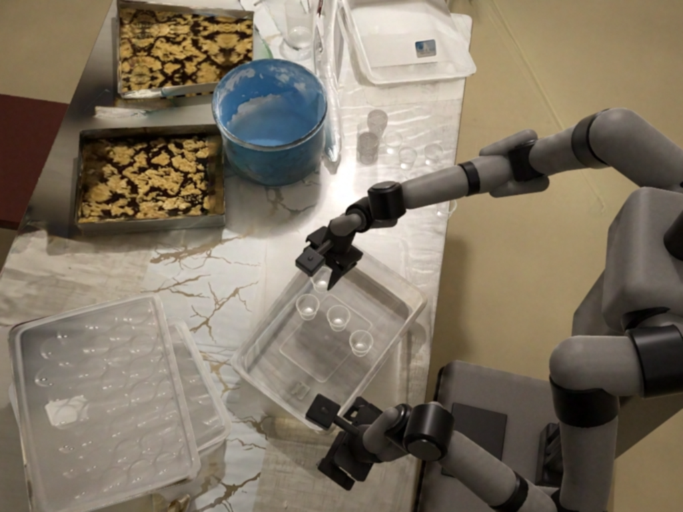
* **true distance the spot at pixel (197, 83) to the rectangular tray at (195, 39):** 0.15 m
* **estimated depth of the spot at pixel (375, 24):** 2.01 m
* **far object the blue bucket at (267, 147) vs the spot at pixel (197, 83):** The spot at pixel (197, 83)
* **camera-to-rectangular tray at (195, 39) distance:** 1.94 m
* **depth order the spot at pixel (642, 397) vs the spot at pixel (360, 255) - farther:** The spot at pixel (360, 255)
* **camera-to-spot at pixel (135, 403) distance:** 1.36 m
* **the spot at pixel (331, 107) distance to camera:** 1.81 m
